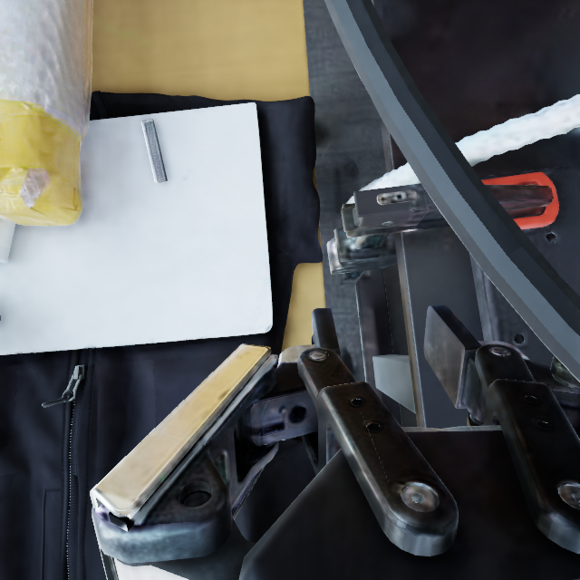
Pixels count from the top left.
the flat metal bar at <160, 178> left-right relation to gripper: left
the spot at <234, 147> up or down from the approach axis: up
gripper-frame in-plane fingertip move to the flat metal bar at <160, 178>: left 14.5 cm, up 3.5 cm
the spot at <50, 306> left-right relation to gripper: left
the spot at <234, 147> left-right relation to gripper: left
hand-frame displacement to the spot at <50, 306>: left 23.5 cm, down 6.5 cm, forward 18.0 cm
